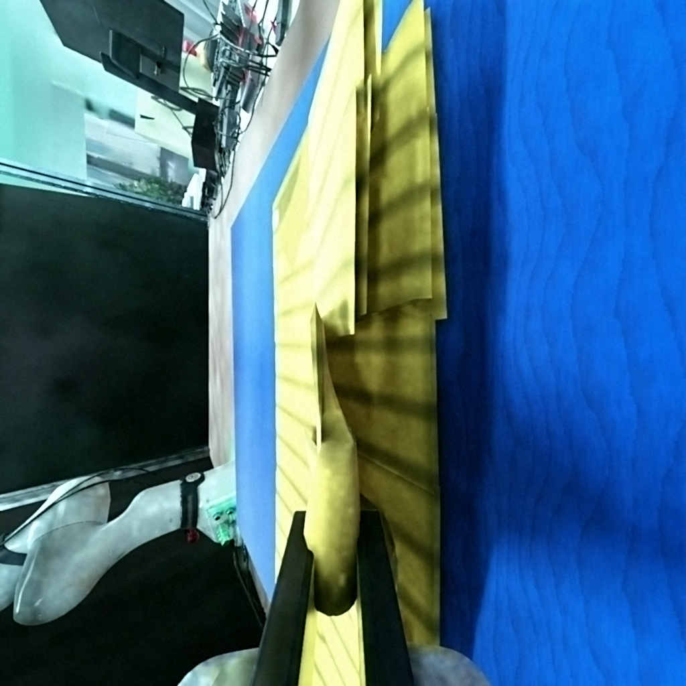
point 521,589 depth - 73 millimetres
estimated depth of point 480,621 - 82 millimetres
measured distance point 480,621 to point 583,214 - 130 millimetres
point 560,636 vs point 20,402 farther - point 20,402
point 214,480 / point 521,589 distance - 759 millimetres
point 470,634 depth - 85 millimetres
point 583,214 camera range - 61 millimetres
